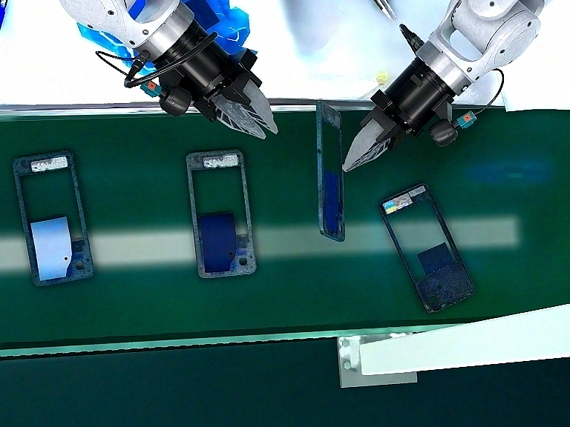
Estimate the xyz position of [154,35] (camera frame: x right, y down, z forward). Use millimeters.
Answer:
(-141, -194, 1274)

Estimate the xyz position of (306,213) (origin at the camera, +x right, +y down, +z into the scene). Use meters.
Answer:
(0.029, 0.000, 1.561)

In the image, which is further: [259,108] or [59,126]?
[59,126]

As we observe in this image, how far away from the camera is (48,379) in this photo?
144.5cm

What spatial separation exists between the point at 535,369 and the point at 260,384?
375 mm

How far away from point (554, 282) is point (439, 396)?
23.3cm

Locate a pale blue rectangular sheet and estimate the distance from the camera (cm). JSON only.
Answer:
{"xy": [49, 249], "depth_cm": 147.8}

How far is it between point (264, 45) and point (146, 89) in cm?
32.6

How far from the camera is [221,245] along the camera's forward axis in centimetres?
152.4

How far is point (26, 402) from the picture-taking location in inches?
56.48

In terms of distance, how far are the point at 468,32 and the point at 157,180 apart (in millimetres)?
439

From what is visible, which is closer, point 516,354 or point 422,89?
point 516,354

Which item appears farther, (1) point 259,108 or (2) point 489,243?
(2) point 489,243

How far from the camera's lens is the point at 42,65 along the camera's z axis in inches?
59.03

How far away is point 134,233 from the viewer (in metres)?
1.51

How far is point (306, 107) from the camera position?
158.2 centimetres

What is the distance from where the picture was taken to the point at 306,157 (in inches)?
61.96

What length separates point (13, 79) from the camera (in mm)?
1487
